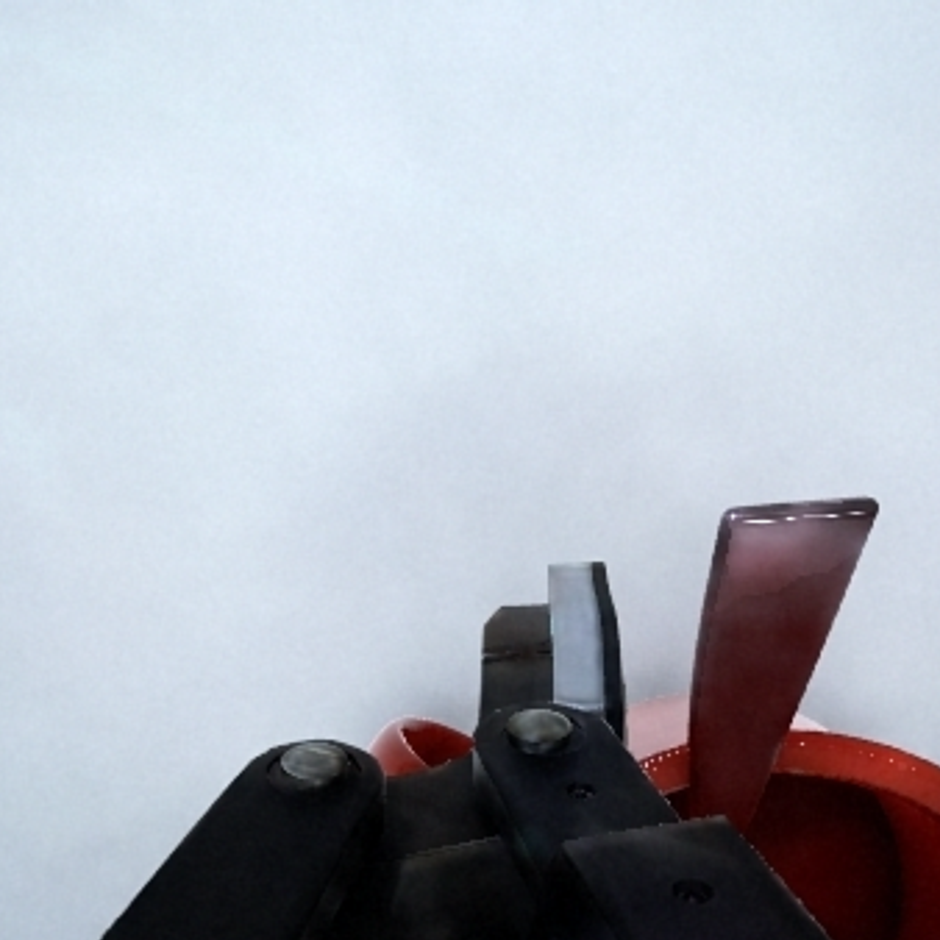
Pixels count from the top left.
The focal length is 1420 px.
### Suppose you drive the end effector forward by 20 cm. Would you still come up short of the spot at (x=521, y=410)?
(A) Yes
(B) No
(B)

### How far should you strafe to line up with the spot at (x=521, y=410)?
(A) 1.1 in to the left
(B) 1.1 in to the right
(A)

